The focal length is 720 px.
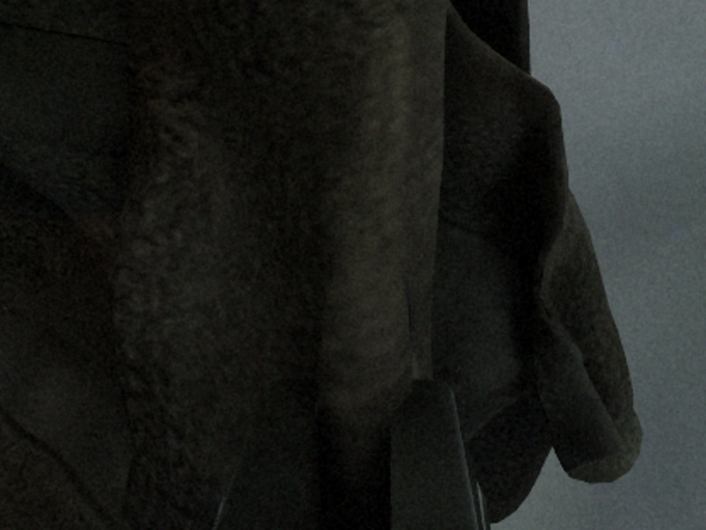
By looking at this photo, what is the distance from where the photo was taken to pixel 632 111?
0.83m

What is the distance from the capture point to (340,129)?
0.09 meters

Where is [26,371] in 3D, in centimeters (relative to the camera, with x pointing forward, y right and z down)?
(26.5, -11.5, 3.7)

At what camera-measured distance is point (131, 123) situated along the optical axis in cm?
14.5

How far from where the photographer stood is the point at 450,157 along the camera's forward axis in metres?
0.13

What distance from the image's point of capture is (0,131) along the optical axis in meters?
0.15

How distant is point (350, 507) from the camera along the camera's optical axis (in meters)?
0.07

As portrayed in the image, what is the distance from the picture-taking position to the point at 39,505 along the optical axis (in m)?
0.24

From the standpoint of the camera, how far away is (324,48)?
3.64 inches

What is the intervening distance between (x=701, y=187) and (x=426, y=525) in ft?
3.21

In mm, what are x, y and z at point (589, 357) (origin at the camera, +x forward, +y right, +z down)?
(166, 56, 21)

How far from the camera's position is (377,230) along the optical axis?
0.270 feet

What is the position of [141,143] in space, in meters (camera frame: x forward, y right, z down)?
(0.137, -0.040, -0.023)
